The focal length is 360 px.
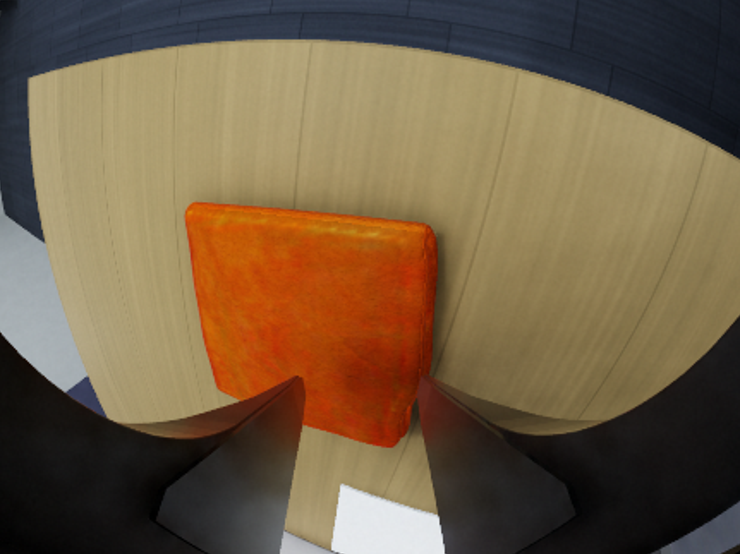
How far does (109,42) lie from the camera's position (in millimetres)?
625

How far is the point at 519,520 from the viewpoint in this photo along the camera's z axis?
43 millimetres

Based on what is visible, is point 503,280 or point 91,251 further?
point 91,251

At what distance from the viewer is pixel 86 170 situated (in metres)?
0.17

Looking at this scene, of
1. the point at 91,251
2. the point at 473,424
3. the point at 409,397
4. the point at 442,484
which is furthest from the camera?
the point at 91,251

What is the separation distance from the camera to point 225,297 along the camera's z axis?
0.479 ft

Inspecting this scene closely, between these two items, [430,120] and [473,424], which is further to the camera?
[430,120]

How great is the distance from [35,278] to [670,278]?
1.61 metres

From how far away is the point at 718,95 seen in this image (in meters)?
0.32

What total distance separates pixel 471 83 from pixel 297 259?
0.08 m

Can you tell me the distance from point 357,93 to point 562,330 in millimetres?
109

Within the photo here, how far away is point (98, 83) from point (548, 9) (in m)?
0.55

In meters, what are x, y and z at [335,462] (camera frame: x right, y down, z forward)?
(-0.020, 0.112, 0.198)

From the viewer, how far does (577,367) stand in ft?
0.40

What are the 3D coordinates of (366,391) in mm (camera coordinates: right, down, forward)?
(-1, 47, 142)

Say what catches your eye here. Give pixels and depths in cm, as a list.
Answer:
- white sheet [412,549]: 22.1 cm
- orange folded towel [297,299]: 13.1 cm

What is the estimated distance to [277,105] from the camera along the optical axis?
118 millimetres

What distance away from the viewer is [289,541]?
27.6cm
